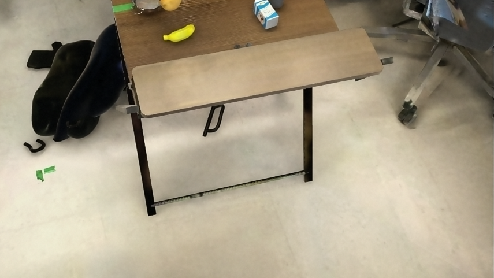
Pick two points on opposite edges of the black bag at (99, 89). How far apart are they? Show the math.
Actual size ≈ 16.5 cm
Edge pixels: (78, 79), (117, 99)
Size in pixels = √((117 - 78)² + (99 - 79)²) = 44 px
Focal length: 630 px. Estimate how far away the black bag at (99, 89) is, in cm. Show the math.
Distance from the camera = focal length · actual size / size in pixels = 630 · 16.5 / 44 = 236.2 cm
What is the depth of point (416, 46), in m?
2.744
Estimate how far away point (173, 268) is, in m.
2.149
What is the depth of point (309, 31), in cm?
184.3
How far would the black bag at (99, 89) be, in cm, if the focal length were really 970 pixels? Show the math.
Distance from the camera = focal length · actual size / size in pixels = 970 · 16.5 / 44 = 363.8 cm
